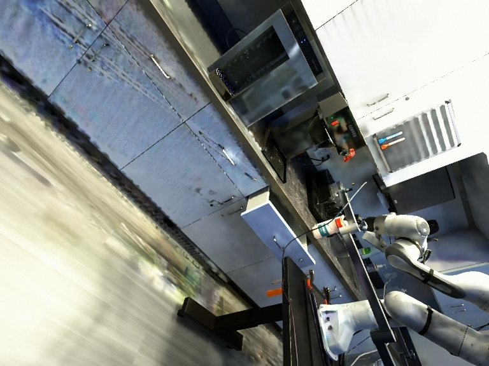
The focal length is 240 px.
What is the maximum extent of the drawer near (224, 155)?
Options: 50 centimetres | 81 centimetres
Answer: 50 centimetres
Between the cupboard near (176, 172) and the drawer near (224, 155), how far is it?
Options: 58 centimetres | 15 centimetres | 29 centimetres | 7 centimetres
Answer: 29 centimetres
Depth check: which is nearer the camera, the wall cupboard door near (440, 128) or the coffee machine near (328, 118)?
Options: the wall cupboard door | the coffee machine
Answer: the coffee machine
